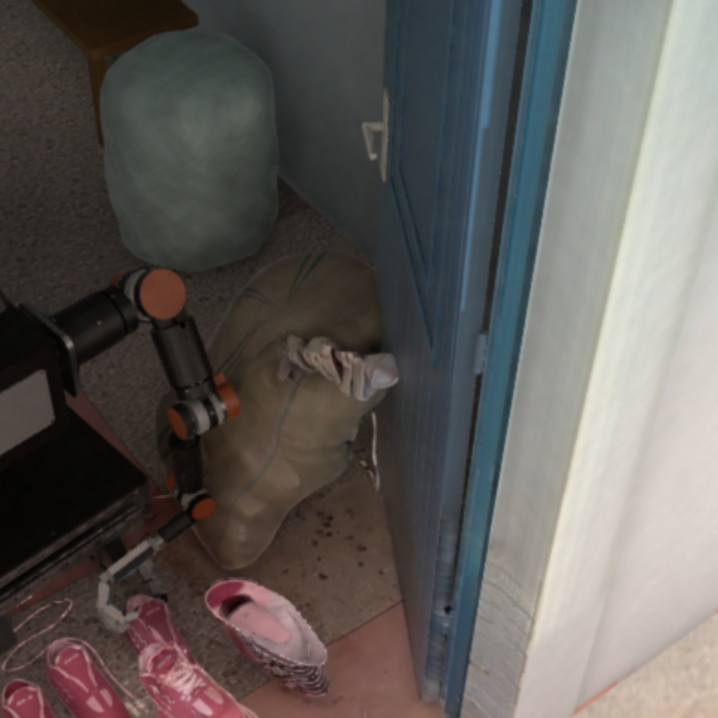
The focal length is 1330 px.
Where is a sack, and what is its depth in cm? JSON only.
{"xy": [157, 163], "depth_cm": 386.8}
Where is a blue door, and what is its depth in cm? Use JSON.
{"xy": [452, 144], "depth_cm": 222.1}
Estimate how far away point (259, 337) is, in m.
3.336
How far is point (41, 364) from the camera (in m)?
2.868
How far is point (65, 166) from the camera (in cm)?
455.4
